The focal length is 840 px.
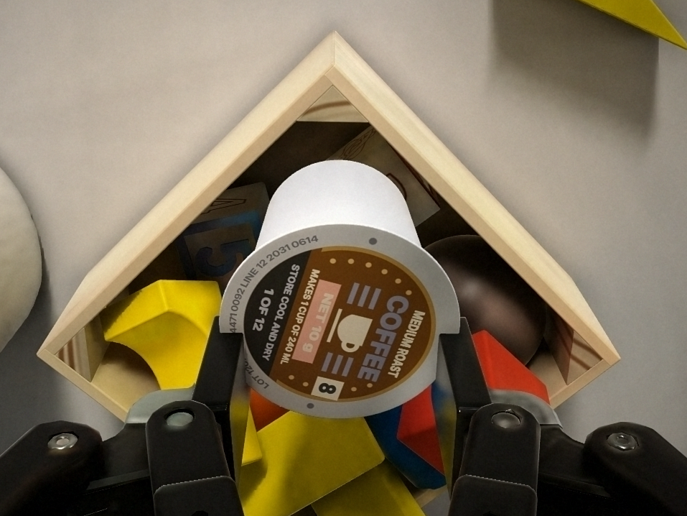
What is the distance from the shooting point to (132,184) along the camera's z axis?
1.003ft

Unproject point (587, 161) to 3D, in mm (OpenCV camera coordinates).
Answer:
(89, -35, 304)

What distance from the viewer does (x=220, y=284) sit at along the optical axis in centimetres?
28.5

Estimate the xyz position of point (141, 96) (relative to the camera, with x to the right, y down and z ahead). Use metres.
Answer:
(-0.071, -0.057, 0.293)

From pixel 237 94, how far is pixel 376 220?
5.36 inches

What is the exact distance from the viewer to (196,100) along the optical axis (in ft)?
0.962

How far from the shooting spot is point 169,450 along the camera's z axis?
13.3 cm

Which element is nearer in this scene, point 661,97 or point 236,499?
point 236,499

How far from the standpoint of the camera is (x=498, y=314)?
26.9 cm

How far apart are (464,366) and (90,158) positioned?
0.620 ft

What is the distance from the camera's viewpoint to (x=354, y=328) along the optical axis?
174 millimetres

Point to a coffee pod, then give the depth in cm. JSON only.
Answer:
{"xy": [335, 251], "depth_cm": 16.4}

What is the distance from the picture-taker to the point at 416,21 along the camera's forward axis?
0.929ft

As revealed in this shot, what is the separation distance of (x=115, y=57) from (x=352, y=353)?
0.534ft

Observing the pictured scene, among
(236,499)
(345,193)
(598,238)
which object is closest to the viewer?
(236,499)

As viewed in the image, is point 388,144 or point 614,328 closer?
point 388,144

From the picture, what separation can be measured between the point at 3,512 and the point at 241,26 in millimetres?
201

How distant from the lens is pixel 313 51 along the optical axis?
28.1 centimetres
